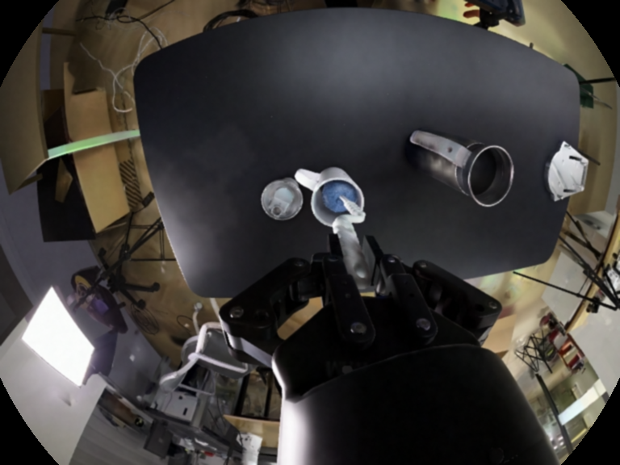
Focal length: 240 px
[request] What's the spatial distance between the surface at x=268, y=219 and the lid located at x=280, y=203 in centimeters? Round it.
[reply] 6
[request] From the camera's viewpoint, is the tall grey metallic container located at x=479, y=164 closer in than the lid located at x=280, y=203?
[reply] Yes.
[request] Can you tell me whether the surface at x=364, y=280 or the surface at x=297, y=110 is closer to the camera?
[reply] surface at x=364, y=280
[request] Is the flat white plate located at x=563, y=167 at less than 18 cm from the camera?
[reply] No.
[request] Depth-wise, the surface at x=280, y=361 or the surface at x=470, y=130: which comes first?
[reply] surface at x=280, y=361
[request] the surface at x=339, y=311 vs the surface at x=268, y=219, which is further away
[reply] surface at x=268, y=219
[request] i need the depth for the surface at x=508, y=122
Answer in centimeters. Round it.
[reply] 39
